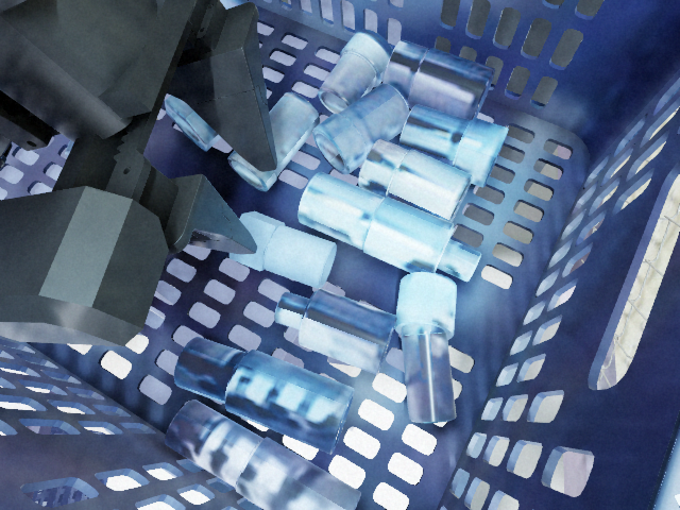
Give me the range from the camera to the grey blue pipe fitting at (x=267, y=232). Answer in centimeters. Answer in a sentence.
The distance between the lens and the grey blue pipe fitting at (x=267, y=232) is 26.9 centimeters.
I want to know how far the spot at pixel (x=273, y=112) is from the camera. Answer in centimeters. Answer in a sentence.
From the viewpoint of this photo, the spot at pixel (x=273, y=112) is 29.8 centimeters away.
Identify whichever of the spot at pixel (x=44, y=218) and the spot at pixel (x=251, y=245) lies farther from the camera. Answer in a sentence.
Of the spot at pixel (x=44, y=218) and the spot at pixel (x=251, y=245), the more distant from the viewpoint is the spot at pixel (x=251, y=245).
